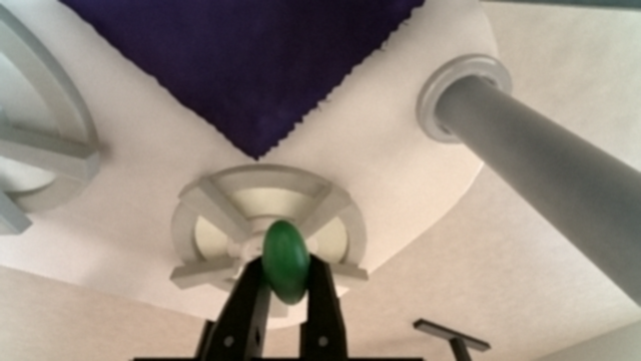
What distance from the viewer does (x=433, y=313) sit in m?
1.462

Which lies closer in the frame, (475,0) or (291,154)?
(475,0)

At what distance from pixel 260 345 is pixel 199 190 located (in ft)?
0.250

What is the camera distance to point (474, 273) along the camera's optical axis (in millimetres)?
1246

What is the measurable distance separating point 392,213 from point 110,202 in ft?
0.566

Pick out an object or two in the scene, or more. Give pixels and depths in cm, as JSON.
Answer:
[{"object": "green ellipsoid", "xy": [289, 285], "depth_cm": 10.6}]

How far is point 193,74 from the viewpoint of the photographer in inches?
3.95

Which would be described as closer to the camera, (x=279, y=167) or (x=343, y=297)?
(x=279, y=167)

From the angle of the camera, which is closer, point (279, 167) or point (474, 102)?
point (474, 102)

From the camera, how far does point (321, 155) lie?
0.142 meters

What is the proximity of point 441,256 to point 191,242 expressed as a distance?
1.206 meters

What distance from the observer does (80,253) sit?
182 mm

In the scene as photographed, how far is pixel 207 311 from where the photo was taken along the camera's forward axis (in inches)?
9.16

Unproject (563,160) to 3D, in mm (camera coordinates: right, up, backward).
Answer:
(62, 5, -67)

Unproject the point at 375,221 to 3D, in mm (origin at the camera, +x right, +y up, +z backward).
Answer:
(36, -27, -173)

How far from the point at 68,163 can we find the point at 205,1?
9.9 cm

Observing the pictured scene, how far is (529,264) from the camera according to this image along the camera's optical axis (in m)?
1.218

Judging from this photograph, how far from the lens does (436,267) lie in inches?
47.58
